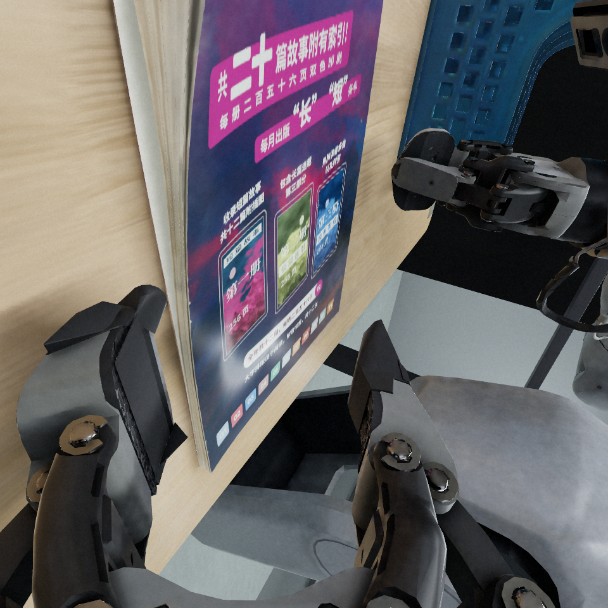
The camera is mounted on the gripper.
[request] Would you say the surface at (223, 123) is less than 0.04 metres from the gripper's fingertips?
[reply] no
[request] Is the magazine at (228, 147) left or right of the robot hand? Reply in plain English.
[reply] For the magazine, it's left.
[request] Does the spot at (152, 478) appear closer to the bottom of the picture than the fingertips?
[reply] Yes.
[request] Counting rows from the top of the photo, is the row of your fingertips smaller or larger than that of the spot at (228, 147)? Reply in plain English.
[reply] The row number is larger for the fingertips.
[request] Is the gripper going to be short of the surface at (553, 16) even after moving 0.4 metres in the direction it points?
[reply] no
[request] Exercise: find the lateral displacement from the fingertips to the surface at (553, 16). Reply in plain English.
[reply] Best guess: 0.212 metres to the right.
